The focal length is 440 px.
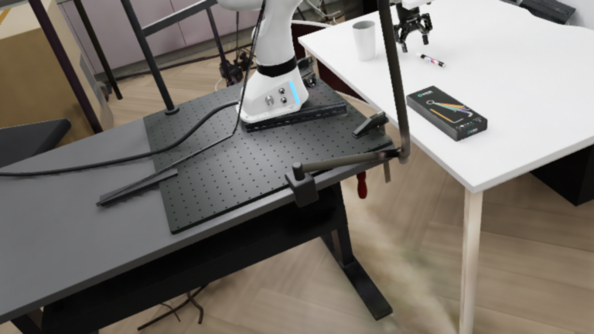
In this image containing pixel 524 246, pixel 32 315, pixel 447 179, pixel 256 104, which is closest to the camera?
pixel 256 104

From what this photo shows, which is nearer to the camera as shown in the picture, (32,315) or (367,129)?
(367,129)

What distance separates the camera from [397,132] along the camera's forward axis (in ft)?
8.225

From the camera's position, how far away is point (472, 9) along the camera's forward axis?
5.988ft

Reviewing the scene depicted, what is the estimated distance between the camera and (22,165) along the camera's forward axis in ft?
4.763

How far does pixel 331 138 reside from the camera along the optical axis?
47.61 inches

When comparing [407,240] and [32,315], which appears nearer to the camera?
[32,315]

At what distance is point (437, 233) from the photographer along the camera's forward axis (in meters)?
1.872

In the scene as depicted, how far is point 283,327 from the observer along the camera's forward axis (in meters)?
1.656

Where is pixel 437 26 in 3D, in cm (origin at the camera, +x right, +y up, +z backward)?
(55.8, 55.8, -176.0)

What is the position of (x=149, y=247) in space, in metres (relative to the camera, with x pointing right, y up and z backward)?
(-0.340, -0.185, -1.022)

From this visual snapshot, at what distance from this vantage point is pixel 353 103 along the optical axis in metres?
2.846

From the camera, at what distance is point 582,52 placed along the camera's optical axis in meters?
1.392

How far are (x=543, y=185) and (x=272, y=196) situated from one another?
1.468 meters

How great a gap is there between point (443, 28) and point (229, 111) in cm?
91.8

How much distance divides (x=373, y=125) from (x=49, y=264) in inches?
34.37

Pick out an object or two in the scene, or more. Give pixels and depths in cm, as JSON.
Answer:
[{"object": "white mug", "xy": [364, 30], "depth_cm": 155.9}, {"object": "black hex key set box", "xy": [432, 100], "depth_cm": 128.0}]

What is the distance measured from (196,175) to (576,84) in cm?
109.8
